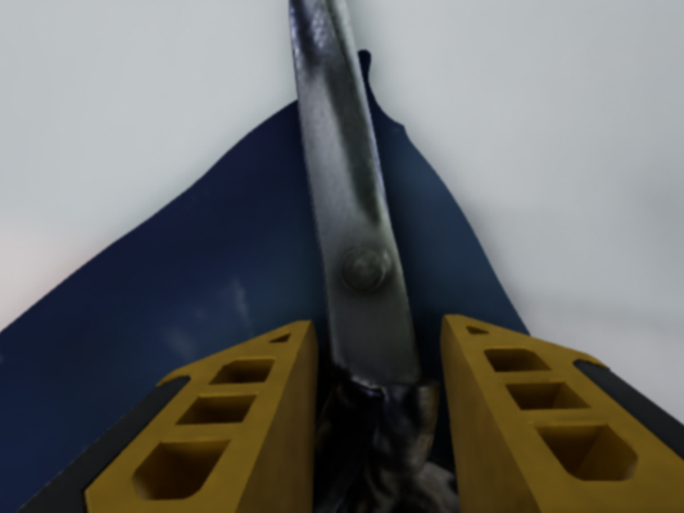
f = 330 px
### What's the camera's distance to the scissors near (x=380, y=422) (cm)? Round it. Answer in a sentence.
The photo places the scissors near (x=380, y=422) at a depth of 9 cm.

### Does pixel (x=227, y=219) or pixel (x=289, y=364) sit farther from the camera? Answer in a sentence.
Comparing pixel (x=227, y=219) with pixel (x=289, y=364), the object at greater depth is pixel (x=227, y=219).

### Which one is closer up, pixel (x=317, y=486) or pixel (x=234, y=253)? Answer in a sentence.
Of the two, pixel (x=317, y=486) and pixel (x=234, y=253), the one nearest the camera is pixel (x=317, y=486).

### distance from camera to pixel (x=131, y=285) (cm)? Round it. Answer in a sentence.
From where the picture was taken, pixel (x=131, y=285) is about 11 cm away.

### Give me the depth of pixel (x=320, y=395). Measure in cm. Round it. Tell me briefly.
Pixel (x=320, y=395) lies at roughly 10 cm from the camera.

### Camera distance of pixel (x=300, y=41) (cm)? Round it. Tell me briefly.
Along the camera's viewing axis, pixel (x=300, y=41) is 10 cm out.

